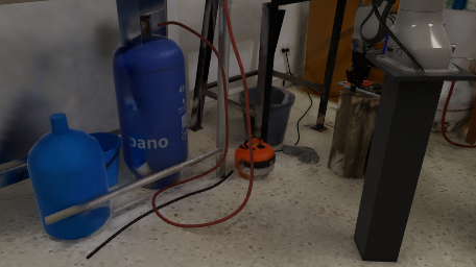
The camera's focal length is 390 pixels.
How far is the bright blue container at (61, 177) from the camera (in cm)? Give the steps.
Physical size ≈ 47.6 cm
Opposite edges: (53, 113), (84, 237)
Size in pixels = √((84 - 53)² + (237 - 113)²) = 128 px
Distance = focal length × physical size / size in pixels = 390 × 47.6 / 128 = 145.0 cm
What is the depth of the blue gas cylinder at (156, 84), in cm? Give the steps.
Physical size ≈ 29.1 cm
Opposite edges: (114, 89), (185, 81)
Size in pixels = √((185 - 114)² + (89 - 81)²) = 71 px
Distance = focal length × physical size / size in pixels = 390 × 29.1 / 71 = 159.8 cm
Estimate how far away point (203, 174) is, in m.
1.774
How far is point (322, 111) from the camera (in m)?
2.208
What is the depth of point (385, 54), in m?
1.120
